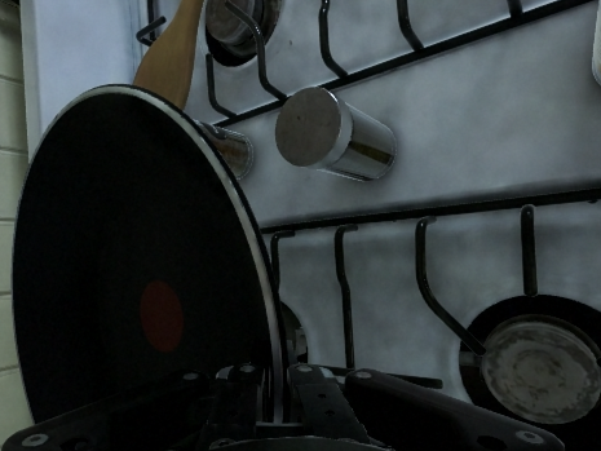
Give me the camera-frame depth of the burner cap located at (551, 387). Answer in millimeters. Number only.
251
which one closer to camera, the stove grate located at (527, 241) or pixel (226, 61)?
stove grate located at (527, 241)
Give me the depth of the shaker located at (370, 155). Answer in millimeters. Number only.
263
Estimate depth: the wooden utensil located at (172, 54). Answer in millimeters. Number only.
374
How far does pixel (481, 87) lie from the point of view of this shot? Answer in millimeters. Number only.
271
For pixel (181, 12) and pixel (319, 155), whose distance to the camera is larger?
pixel (181, 12)
